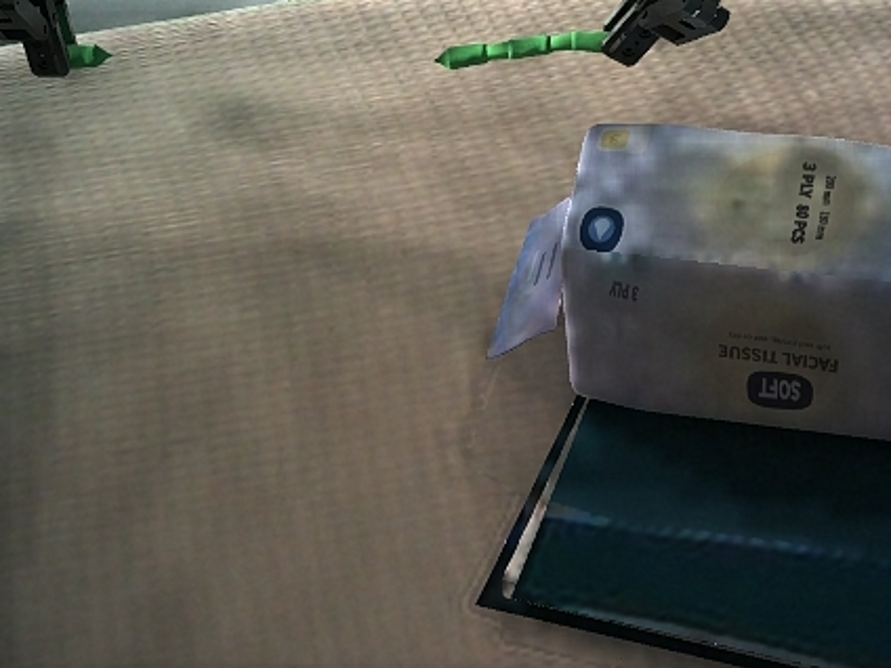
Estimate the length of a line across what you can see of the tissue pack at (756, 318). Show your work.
Physical size ≈ 13.7 cm
Edge pixels: (744, 421), (779, 134)
Apparent size = √((779 - 744)² + (421 - 134)²) = 289 px
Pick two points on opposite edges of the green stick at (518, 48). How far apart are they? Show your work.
Physical size ≈ 9.5 cm
Edge pixels: (435, 59), (602, 39)
Apparent size = √((602 - 435)² + (59 - 39)²) = 168 px
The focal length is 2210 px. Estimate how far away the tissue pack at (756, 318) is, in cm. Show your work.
Depth = focal length × physical size / apparent size = 2210 × 13.7 / 289 = 104.8 cm
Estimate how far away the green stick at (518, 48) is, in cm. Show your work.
Depth = focal length × physical size / apparent size = 2210 × 9.5 / 168 = 125.0 cm
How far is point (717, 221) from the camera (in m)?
1.000
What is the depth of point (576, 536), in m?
1.028
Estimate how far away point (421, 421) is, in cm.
110.5
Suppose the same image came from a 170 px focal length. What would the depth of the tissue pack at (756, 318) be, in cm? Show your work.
Depth = focal length × physical size / apparent size = 170 × 13.7 / 289 = 8.1 cm
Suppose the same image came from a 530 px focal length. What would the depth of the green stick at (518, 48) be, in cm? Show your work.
Depth = focal length × physical size / apparent size = 530 × 9.5 / 168 = 30.0 cm
